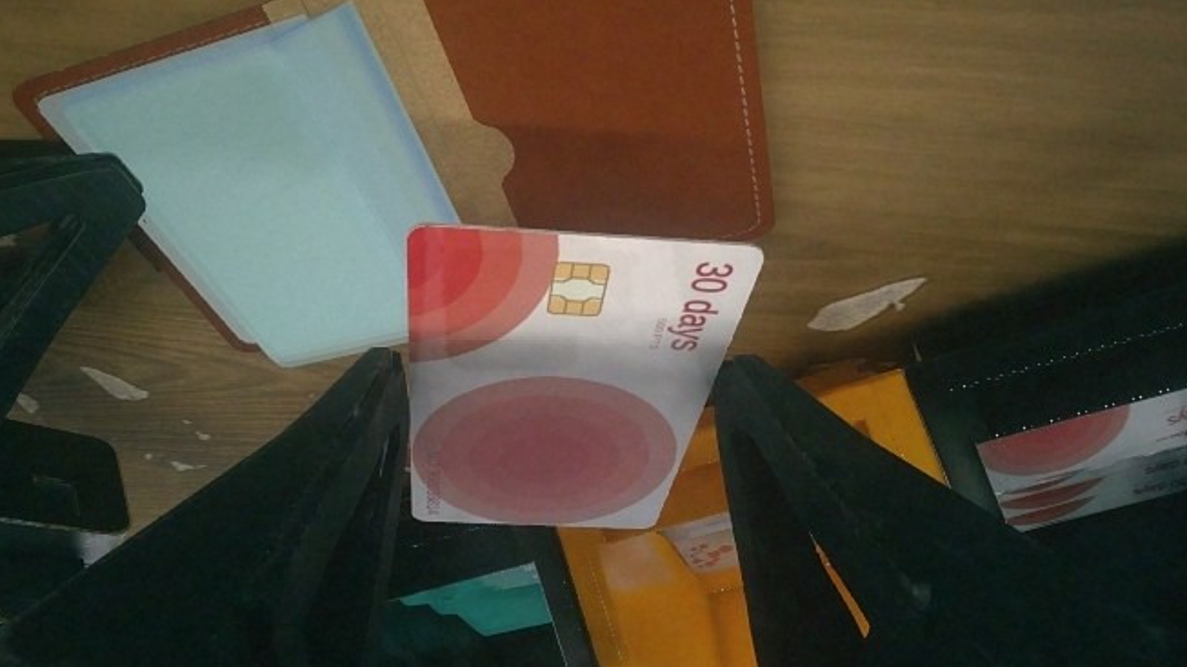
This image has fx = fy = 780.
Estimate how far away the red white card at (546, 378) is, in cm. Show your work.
Physical size ~ 5.4 cm
Opposite edges: (409, 370), (710, 389)
Size in pixels = sqrt((710 - 409)**2 + (389 - 370)**2) = 302 px
Depth = focal length * physical size / size in pixels = 780 * 5.4 / 302 = 13.9 cm
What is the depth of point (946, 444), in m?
0.229
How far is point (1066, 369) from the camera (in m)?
0.227
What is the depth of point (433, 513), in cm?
16.9
